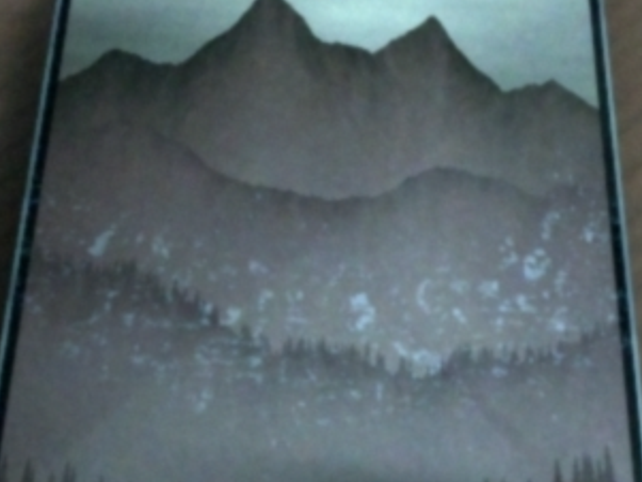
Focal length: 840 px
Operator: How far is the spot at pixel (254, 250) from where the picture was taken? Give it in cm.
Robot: 10.7 cm
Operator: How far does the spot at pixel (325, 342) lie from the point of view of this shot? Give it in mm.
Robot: 103 mm
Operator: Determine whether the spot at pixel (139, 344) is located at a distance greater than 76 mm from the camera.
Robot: Yes
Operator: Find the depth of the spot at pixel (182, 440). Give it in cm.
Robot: 9.7 cm
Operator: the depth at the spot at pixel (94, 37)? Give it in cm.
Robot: 11.9 cm
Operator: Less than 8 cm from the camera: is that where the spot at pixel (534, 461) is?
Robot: No
